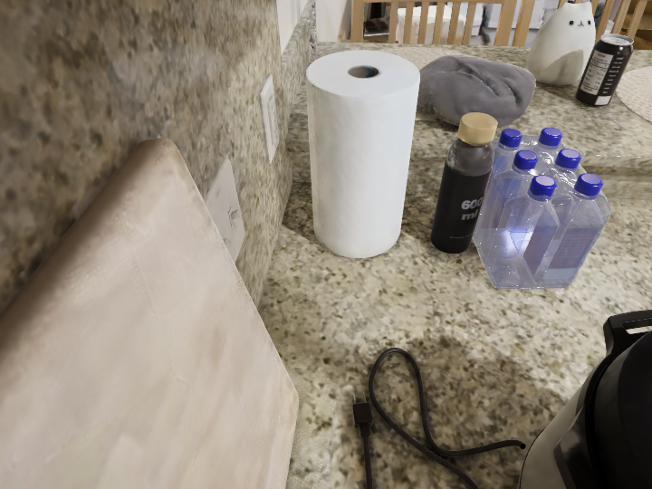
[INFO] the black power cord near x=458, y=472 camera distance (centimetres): 47.2
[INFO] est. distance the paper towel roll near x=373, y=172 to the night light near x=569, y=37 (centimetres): 58.0
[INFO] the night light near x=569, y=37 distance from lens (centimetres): 85.4
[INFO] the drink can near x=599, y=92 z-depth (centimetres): 82.1
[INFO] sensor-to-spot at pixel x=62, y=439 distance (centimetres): 19.4
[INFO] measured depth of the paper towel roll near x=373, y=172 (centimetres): 60.4
